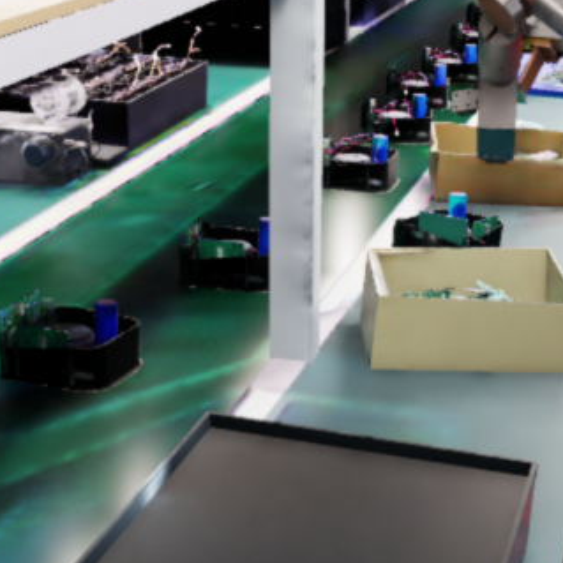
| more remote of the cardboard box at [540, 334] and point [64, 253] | Point [64, 253] |
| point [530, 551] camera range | 1.2 m |
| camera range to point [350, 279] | 1.9 m |
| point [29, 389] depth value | 1.6 m |
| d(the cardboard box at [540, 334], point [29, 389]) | 0.5 m |
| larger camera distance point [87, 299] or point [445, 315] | Point [87, 299] |
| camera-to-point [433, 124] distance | 2.4 m |
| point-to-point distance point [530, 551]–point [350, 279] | 0.7 m |
